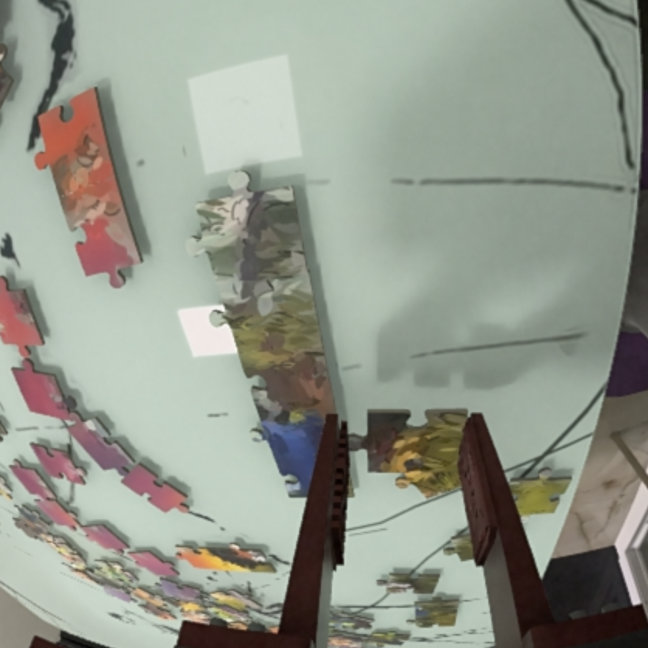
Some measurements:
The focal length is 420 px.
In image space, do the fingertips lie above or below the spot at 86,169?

below

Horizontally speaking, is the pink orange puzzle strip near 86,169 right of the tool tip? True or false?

false

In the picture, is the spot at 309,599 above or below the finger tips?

below

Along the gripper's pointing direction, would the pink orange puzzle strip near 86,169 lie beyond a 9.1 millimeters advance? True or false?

true

